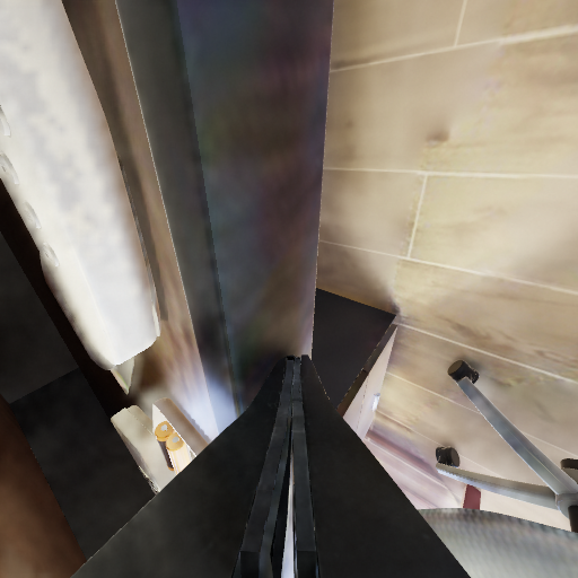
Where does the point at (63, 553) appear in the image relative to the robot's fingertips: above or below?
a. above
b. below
b. below
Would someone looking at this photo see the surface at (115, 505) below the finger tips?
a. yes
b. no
a. yes
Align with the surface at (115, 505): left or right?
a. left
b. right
a. left
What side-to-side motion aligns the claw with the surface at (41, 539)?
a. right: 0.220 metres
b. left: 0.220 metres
b. left: 0.220 metres
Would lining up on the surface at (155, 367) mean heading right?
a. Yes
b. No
b. No
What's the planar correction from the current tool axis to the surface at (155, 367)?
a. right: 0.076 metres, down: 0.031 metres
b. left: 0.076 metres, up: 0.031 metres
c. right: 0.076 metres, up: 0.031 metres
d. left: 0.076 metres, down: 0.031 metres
d. left: 0.076 metres, down: 0.031 metres
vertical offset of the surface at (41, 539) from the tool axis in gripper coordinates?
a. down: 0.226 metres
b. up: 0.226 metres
a. down: 0.226 metres
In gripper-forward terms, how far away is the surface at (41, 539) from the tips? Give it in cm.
0.9 centimetres.
